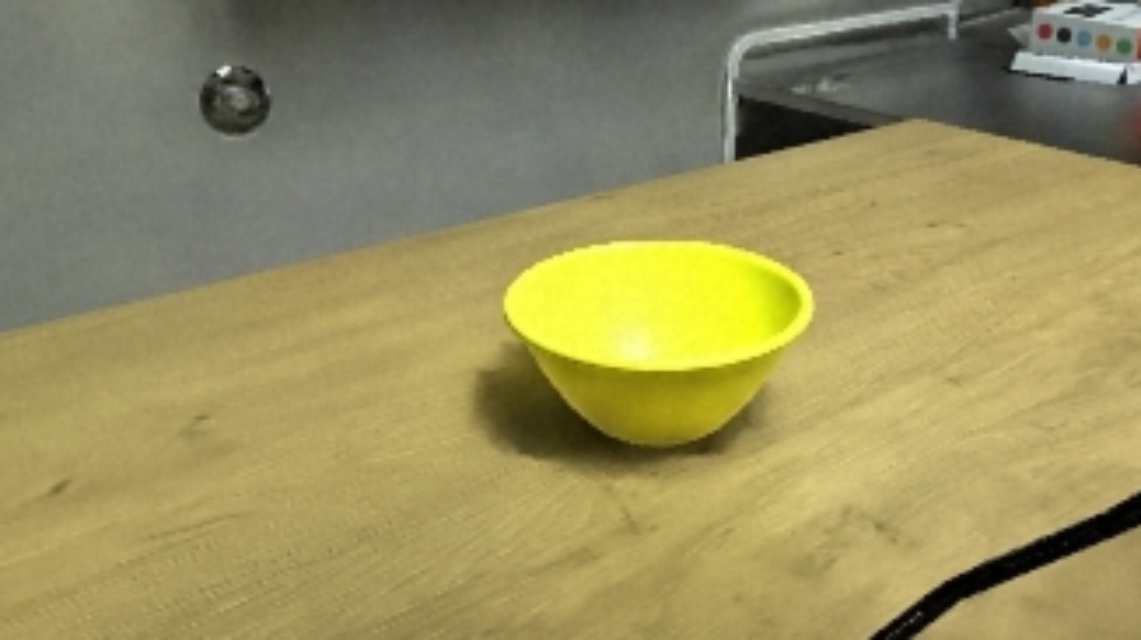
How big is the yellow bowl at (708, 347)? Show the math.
Physical size ≈ 13.1 cm
Opposite edges: (525, 342), (786, 342)
Apparent size = 786 - 525 = 261 px
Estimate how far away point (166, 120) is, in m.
1.037
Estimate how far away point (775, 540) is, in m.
0.451
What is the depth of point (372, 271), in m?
0.781
